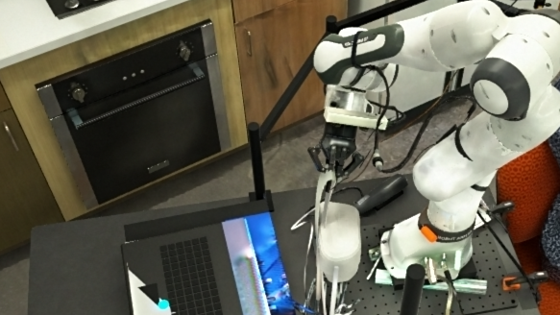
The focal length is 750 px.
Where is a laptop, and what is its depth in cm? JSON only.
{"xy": [168, 281], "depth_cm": 171.1}
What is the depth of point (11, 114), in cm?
229.6
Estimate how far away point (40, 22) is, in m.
2.213
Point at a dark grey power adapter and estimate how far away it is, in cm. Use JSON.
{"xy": [377, 197], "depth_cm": 196.3}
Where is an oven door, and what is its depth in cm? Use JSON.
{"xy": [189, 107], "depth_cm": 263.3}
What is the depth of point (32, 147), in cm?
243.1
